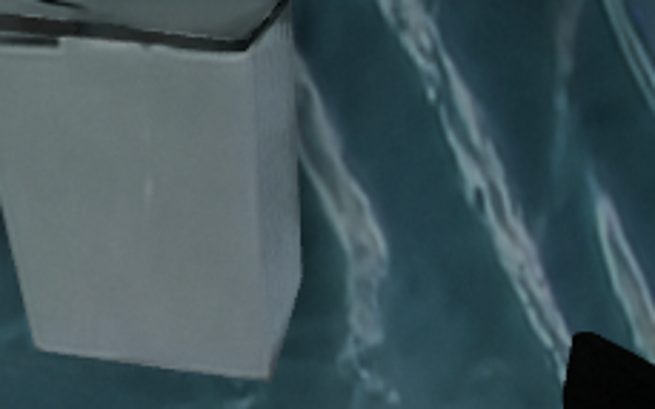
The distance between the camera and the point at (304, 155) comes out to 0.268 meters.
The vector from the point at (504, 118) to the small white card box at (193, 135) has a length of 0.106 meters.
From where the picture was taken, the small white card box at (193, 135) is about 0.204 meters away.
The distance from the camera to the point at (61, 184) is 0.219 meters.
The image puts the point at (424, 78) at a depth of 0.248 meters.
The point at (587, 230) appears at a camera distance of 0.268 meters.
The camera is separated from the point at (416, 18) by 0.239 meters.
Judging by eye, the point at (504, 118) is 0.252 meters from the camera.
